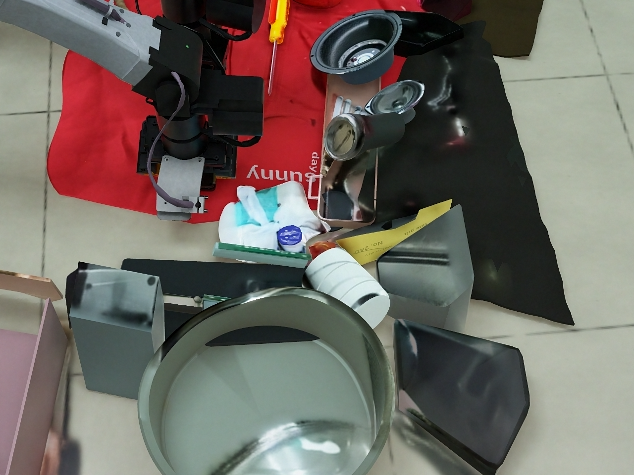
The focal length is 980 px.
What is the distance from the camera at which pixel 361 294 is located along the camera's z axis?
3.701 ft

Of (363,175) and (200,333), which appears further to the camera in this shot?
(363,175)

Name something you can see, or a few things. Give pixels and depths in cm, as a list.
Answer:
- grey box [110,322]: 104.8 cm
- grey-green pot [276,396]: 114.4 cm
- dark grey cylinder [353,136]: 123.5 cm
- small grey speaker [405,90]: 132.8 cm
- black container [479,376]: 111.6 cm

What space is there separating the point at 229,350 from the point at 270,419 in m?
0.101

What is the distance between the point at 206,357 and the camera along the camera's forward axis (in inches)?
45.94

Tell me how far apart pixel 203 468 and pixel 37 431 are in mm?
186

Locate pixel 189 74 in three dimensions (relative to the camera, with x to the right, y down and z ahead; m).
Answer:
(-0.136, -0.174, 1.046)

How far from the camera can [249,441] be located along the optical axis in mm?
1115

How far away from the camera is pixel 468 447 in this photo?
1092mm

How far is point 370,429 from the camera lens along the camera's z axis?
44.31 inches

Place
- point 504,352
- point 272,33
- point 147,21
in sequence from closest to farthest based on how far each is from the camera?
point 147,21 → point 504,352 → point 272,33

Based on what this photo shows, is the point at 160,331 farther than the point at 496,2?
No

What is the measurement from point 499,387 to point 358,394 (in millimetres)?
164

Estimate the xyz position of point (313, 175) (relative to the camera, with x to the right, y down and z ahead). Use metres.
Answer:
(-0.004, -0.082, 1.293)

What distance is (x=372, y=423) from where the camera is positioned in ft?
3.697

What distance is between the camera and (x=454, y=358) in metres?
1.133

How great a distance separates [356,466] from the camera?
3.620 feet

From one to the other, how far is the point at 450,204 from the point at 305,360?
0.911ft
